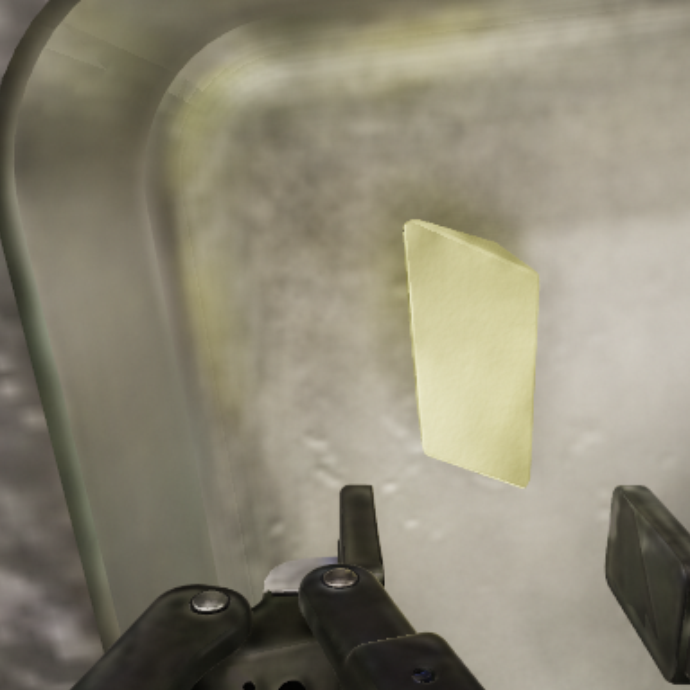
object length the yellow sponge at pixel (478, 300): 2.8 inches
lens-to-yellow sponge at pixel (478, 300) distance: 10.1 inches
